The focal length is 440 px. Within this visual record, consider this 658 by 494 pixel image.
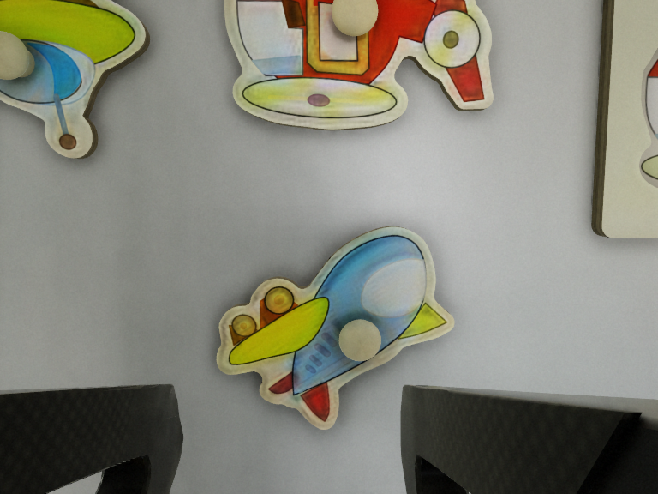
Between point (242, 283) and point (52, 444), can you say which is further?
point (242, 283)

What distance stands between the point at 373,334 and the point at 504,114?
80mm

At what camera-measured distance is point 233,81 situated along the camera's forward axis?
139 millimetres

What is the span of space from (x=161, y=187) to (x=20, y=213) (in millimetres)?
47

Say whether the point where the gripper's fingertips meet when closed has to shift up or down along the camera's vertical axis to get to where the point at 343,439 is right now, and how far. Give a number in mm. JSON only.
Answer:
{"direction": "down", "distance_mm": 35}

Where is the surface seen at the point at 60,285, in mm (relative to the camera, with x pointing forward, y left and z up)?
(147, 89, -13)

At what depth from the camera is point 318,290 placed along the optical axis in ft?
0.470

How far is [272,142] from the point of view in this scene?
141 mm

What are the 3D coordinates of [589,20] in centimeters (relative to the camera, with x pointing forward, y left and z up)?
(13.6, -8.0, 6.9)

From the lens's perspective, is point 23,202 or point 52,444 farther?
point 23,202

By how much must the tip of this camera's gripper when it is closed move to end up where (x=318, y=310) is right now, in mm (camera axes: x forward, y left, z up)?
(64, -3, 11)

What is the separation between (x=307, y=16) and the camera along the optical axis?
5.22 inches

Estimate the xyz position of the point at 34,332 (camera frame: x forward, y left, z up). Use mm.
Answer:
(149, 98, -29)

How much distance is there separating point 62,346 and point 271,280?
0.245 feet

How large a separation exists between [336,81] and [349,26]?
0.054 feet

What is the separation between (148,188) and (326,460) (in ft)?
0.361

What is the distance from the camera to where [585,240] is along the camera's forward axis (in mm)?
145

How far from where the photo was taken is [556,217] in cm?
14.4

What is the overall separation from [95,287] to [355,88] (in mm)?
106

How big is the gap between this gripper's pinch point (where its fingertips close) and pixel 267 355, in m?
0.067

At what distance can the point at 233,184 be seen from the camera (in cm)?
14.3

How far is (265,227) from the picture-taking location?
14.4cm

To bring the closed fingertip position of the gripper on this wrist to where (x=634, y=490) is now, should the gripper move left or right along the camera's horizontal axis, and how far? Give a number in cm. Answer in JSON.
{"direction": "right", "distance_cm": 2.2}

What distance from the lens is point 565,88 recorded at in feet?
0.455
